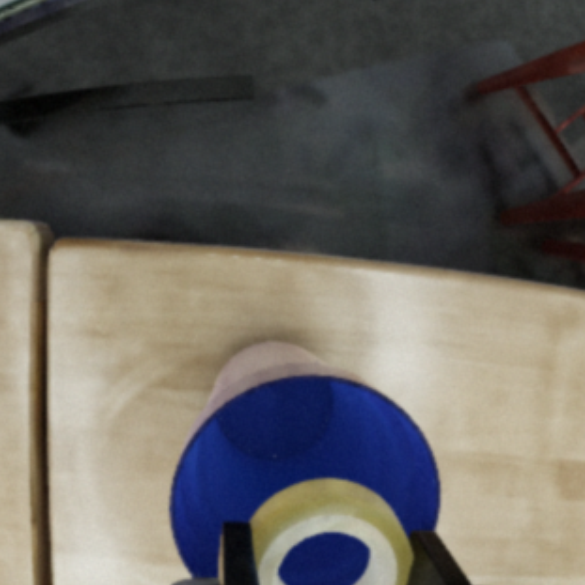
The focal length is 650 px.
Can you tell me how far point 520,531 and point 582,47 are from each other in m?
0.811

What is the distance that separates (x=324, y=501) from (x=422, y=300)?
0.212m

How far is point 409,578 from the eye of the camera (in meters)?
0.155

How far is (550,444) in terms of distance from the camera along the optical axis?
1.196 ft

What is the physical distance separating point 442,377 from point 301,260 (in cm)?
10.0

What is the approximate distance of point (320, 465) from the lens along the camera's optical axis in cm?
31.6

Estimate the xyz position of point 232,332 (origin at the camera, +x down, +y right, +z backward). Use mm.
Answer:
(21, -31, -340)

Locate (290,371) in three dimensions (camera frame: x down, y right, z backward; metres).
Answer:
(0.024, -0.001, -0.202)

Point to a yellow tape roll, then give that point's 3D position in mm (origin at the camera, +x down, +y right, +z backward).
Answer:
[284,516], at (54, -1, -151)

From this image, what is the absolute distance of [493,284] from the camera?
0.353 m

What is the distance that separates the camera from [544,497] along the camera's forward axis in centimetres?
36.7

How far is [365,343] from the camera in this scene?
348 mm

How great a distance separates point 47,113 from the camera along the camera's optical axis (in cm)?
112.2

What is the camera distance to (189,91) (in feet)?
3.777
